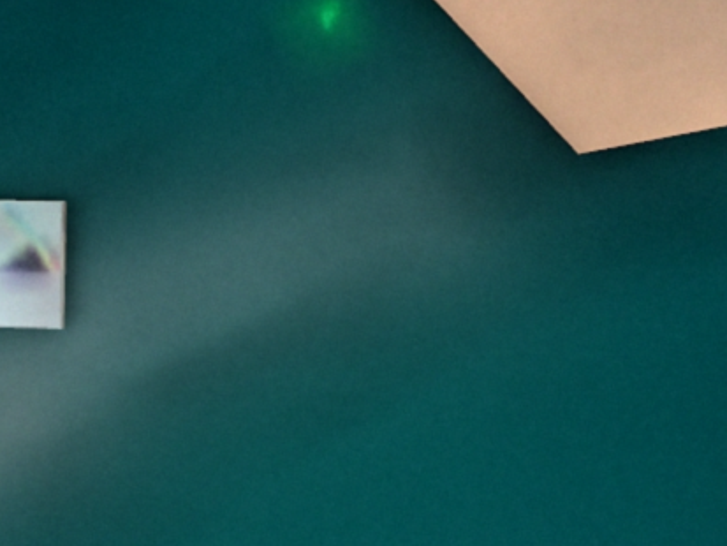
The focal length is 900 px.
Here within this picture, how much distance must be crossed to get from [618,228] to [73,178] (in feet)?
0.480

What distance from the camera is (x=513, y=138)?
24.0cm

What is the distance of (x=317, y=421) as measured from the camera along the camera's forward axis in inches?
9.52

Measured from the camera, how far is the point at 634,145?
24.0 cm

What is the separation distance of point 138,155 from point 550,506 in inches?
5.68

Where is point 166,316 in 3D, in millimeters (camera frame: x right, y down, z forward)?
(-53, 12, 241)

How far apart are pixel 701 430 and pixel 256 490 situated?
0.119 meters

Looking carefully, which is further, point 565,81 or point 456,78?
point 456,78

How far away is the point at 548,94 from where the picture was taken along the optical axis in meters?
0.228

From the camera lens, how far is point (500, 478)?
0.794ft

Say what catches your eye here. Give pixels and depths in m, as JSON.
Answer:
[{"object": "small whitish rectangle", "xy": [13, 265], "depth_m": 0.237}]

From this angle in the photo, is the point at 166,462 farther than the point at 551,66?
Yes

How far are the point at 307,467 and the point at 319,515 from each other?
0.013 meters

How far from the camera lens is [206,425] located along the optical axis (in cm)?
24.2

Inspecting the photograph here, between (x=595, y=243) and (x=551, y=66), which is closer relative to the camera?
(x=551, y=66)

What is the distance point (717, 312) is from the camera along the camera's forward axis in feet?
0.789

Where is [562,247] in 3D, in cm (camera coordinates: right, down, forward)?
(5.3, -0.7, 24.0)

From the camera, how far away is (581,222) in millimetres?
240
